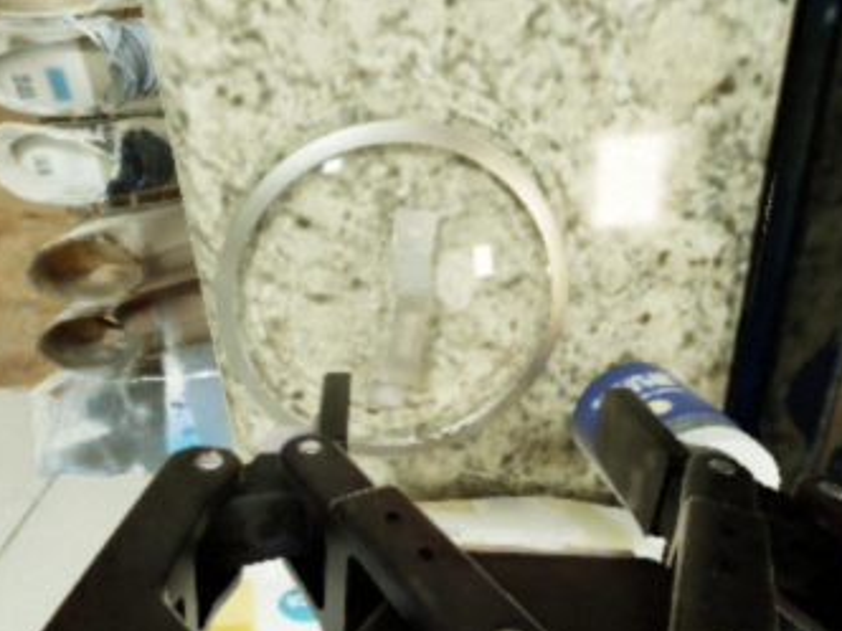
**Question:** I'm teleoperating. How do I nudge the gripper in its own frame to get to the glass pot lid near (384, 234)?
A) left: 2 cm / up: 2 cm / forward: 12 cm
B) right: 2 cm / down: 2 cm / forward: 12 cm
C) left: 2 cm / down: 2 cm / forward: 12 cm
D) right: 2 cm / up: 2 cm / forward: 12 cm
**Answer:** A) left: 2 cm / up: 2 cm / forward: 12 cm

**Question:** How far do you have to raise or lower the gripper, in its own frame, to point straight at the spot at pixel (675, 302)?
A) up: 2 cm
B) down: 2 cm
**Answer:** B) down: 2 cm

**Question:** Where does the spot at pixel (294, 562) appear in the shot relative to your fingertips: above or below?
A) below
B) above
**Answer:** A) below

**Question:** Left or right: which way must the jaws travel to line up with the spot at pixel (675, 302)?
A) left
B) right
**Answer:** B) right

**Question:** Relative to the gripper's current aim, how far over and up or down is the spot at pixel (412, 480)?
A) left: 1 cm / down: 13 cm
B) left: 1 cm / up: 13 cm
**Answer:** A) left: 1 cm / down: 13 cm

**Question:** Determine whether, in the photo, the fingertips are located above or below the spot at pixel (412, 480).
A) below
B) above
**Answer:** B) above

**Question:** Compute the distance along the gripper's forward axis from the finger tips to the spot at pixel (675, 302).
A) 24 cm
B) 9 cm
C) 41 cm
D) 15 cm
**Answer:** D) 15 cm

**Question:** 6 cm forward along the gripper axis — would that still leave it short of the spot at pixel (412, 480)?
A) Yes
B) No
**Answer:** A) Yes

